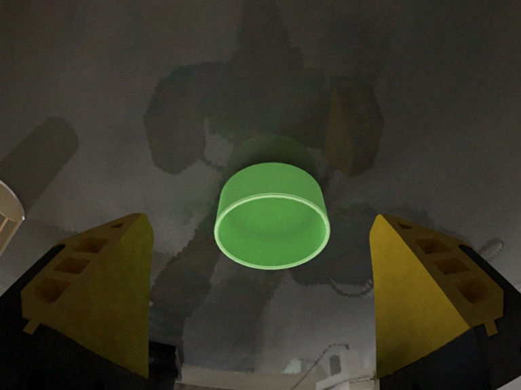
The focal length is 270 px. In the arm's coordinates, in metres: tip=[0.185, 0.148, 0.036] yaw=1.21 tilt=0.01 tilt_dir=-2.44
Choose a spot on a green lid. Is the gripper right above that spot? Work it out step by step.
Green lid: pixel (271, 207)
Going straight down, the gripper lands at: (262, 197)
Gap right in the picture ≈ 0.004 m
Gap up in the picture ≈ -0.006 m
Picture right, in the arm's axes = (cos(yaw), sin(yaw)) = (cos(1.21), sin(1.21)) = (0.353, 0.936)
Picture up, in the arm's axes = (-sin(yaw), cos(yaw)) = (-0.936, 0.353)
Move = gap right × picture right + gap up × picture up = 0.004 × (0.353, 0.936) + (-0.006) × (-0.936, 0.353) = (0.007, 0.002) m
New position = tip + move = (0.185, 0.148) + (0.007, 0.002) = (0.192, 0.150) m
Distance to move = √(0.007² + 0.002²) = 0.007 m
Lined up (within 0.02 m)? 0.007 < 0.02, so yes
